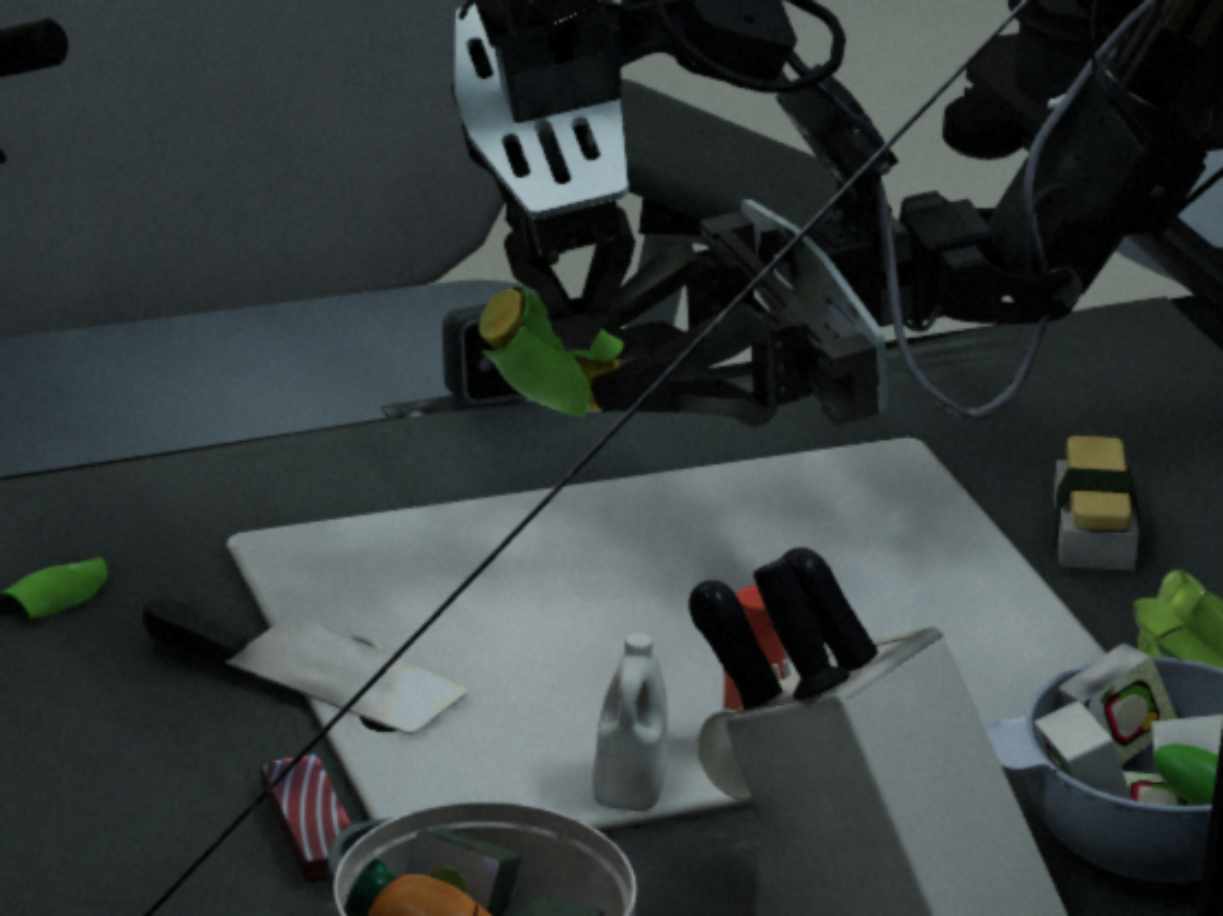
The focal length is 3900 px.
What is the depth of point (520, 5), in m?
1.60
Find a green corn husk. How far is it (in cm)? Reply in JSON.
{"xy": [40, 594], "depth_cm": 177.4}
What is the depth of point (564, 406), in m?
1.75
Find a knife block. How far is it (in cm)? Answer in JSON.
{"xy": [901, 761], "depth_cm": 151.7}
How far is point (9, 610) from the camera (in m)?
1.78
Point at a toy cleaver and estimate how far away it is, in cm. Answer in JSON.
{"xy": [305, 649], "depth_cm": 174.6}
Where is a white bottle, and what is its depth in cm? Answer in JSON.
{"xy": [643, 730], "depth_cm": 163.7}
